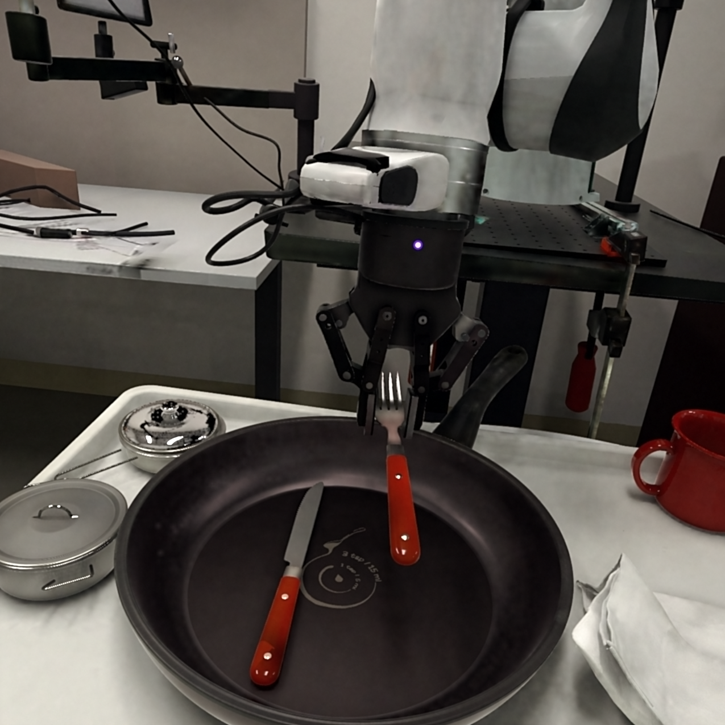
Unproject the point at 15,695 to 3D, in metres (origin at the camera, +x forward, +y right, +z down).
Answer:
(0.368, -0.205, 0.197)

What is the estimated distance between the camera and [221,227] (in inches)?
58.31

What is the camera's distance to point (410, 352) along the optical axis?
48.9cm

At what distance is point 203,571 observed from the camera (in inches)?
18.26

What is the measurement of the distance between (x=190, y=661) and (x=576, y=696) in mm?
245

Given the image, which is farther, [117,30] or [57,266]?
[117,30]

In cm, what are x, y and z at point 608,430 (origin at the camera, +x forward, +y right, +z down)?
(209.9, 83.0, 22.8)

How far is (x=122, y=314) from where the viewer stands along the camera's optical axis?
2.082 meters

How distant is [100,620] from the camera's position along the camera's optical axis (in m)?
0.421

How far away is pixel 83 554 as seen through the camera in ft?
1.389

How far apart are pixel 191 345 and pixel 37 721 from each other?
5.956 feet

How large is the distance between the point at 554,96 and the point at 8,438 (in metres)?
1.975

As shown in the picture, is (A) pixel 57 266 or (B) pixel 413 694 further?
(A) pixel 57 266

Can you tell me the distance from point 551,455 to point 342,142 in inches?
15.32

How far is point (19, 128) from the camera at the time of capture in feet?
5.986

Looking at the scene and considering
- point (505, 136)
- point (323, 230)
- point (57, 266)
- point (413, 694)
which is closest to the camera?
point (413, 694)

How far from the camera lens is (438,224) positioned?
417 mm
